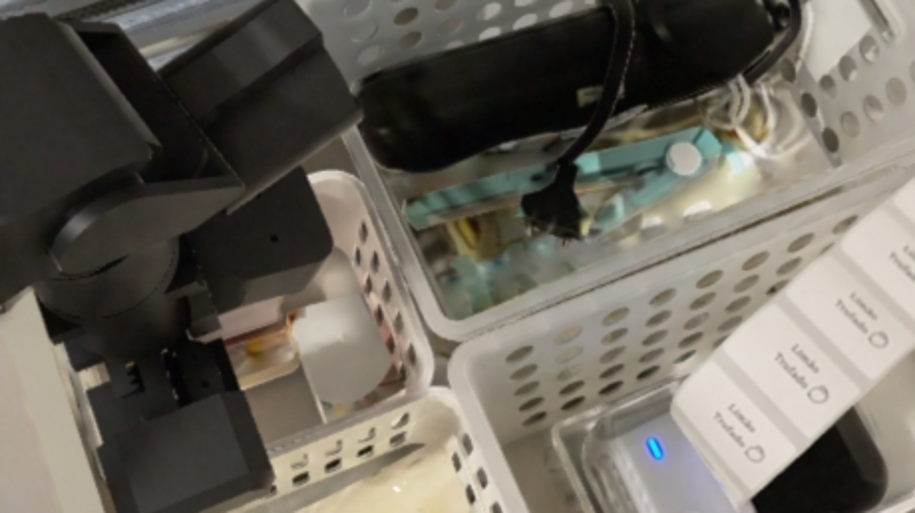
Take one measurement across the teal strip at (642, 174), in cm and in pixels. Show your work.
Actual size ≈ 3.4 cm
Edges: (625, 145), (658, 202)
Size in the image = √((658 - 625)² + (202 - 145)²) = 66 px
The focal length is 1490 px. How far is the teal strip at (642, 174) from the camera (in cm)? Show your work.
Distance from the camera = focal length × actual size / size in the image = 1490 × 3.4 / 66 = 76.8 cm
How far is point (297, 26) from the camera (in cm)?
50.6
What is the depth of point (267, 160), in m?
0.516
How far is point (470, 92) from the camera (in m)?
0.770
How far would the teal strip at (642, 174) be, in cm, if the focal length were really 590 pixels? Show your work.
Distance from the camera = focal length × actual size / size in the image = 590 × 3.4 / 66 = 30.4 cm
